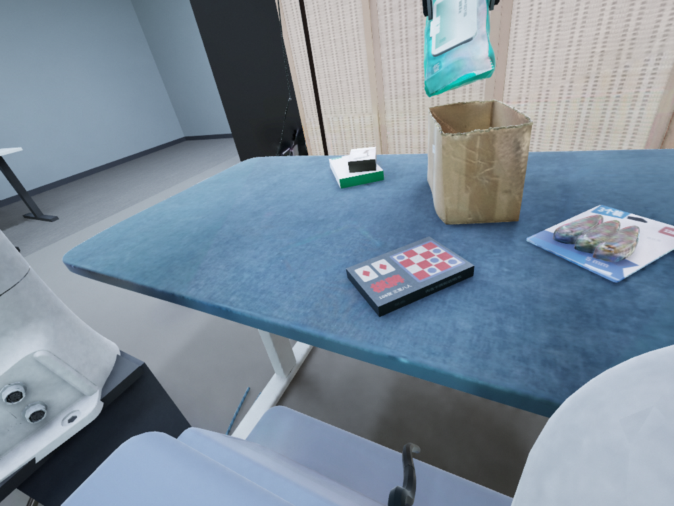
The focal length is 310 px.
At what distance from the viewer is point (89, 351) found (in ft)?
1.15

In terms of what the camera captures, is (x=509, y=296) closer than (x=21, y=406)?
No

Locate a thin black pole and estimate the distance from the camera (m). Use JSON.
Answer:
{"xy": [303, 10], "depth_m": 1.165}

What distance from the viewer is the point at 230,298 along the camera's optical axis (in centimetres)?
46.7

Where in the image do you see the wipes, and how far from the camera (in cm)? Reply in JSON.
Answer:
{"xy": [460, 44], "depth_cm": 44.0}

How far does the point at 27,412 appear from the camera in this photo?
293 millimetres

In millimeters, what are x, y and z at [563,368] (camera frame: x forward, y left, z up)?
(295, -212, -108)

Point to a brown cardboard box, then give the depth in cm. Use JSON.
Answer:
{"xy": [484, 190], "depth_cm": 49.9}

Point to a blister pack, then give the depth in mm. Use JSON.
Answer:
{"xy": [622, 240], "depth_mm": 405}

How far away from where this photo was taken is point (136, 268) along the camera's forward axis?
0.59m

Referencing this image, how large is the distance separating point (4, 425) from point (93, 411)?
64mm

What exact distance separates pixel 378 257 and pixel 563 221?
0.989 feet

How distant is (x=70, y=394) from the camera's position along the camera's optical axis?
322mm

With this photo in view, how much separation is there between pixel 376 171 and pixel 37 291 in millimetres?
642

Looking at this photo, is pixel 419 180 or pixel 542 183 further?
pixel 419 180

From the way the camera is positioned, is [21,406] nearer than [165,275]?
Yes

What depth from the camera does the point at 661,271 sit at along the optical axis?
37.9 cm

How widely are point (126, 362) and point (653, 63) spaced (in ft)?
4.45

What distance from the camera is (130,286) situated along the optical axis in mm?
564

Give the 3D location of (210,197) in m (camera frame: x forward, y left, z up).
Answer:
(0.870, 0.349, 0.154)

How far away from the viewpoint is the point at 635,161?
2.121 ft
